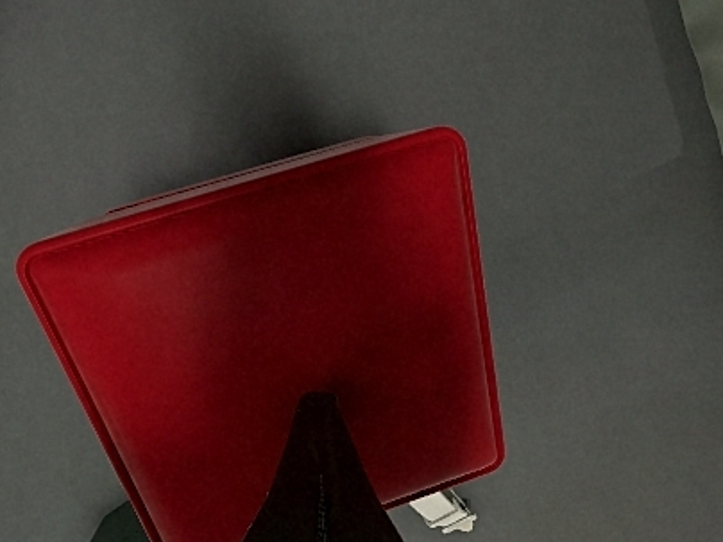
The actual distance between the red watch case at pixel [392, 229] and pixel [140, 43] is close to 0.129 m.
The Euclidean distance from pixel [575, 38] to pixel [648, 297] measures 0.113 m.
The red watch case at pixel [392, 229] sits 0.096 m from the camera.
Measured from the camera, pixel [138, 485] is 0.093 m away.
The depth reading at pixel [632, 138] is 0.185 m.
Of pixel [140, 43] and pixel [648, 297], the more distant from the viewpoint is pixel [648, 297].
